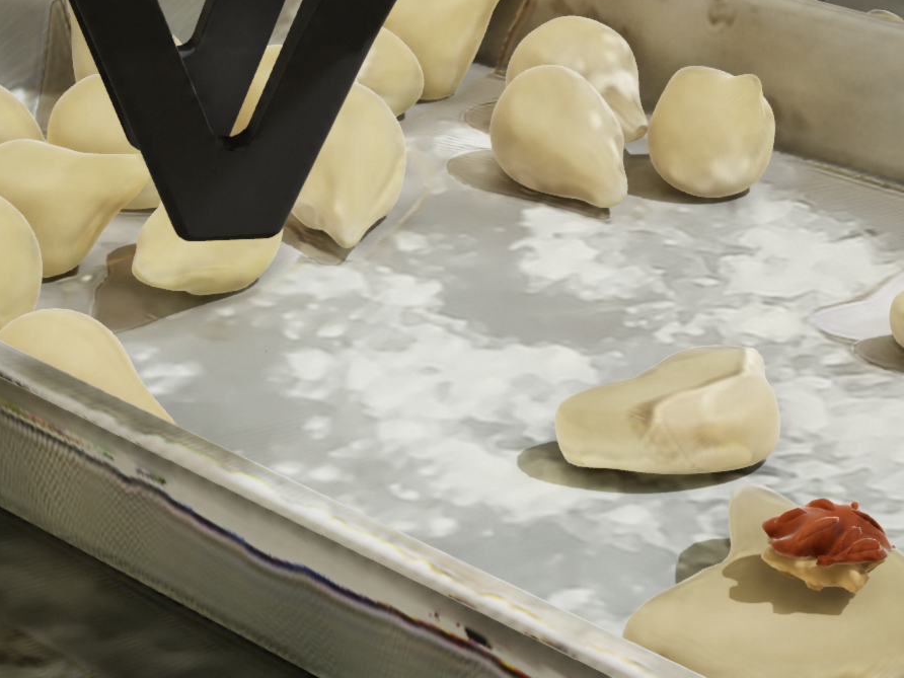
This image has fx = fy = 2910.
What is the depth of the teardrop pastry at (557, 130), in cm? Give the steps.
True size ≈ 3.3 cm
Endpoints: (492, 113), (623, 147)
Apparent size = √((623 − 492)² + (147 − 113)²) = 135 px
Distance from the camera = focal length × true size ÷ apparent size = 2910 × 3.3 ÷ 135 = 71.1 cm
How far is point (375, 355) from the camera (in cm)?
60.5
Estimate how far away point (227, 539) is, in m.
0.487
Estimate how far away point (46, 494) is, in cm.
52.5
